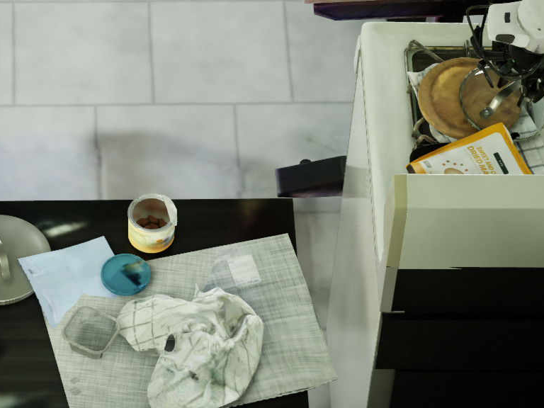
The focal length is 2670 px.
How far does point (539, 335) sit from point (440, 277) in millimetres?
231

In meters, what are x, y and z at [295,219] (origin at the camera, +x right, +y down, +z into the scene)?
(0.051, 0.032, 5.694)

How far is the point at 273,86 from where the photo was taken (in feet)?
19.418

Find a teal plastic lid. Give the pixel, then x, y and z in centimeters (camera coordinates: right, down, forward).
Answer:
(137, 271), at (-23.5, 11.8, 465.6)

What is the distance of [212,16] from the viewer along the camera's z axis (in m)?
6.036

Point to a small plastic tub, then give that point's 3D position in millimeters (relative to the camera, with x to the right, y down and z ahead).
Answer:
(89,334), at (-312, 224, 4575)

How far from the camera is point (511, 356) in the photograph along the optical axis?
4557 millimetres

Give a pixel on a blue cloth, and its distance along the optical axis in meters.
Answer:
[59, 268], 4.640 meters

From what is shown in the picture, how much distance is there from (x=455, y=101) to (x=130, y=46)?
1.462 meters

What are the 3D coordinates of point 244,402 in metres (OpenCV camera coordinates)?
(-0.047, 0.335, 4.505)

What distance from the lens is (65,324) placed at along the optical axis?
178.70 inches

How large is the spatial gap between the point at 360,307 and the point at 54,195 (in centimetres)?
112.2

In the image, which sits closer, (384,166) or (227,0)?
(384,166)

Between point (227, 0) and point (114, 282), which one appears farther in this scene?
point (227, 0)

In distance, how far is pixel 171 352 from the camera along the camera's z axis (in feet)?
14.787

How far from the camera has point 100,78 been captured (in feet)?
19.368

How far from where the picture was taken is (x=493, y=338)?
14.808 feet

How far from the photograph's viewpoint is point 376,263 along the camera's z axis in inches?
177.78

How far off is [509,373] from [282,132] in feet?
4.534

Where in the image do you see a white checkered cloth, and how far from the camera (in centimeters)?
(229,336), 455.5 centimeters

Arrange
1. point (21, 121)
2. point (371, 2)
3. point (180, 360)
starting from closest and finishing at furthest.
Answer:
1. point (180, 360)
2. point (371, 2)
3. point (21, 121)

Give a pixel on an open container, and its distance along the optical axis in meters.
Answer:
[142,202], 4.696 meters
